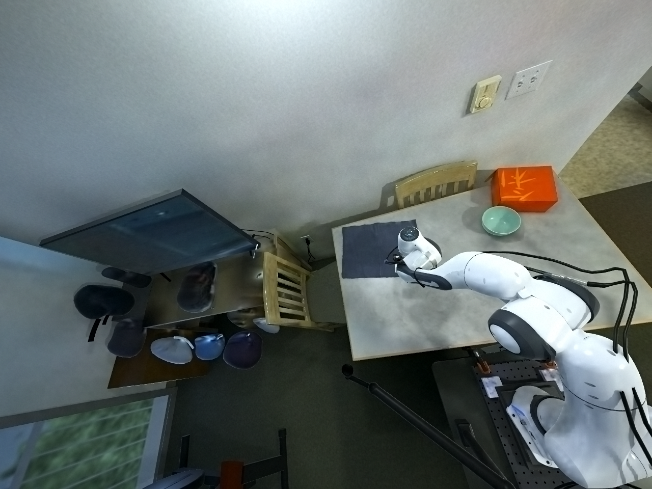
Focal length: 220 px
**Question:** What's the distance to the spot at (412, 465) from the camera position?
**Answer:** I'd estimate 4.6 feet.

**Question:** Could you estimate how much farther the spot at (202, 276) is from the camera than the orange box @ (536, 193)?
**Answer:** The spot at (202, 276) is 1.2 feet farther back.

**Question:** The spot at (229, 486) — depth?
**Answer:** That's 4.1 feet.

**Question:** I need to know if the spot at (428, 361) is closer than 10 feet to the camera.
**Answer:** Yes.

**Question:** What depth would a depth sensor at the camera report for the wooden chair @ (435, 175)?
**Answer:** The camera is 3.9 feet from the wooden chair @ (435, 175).

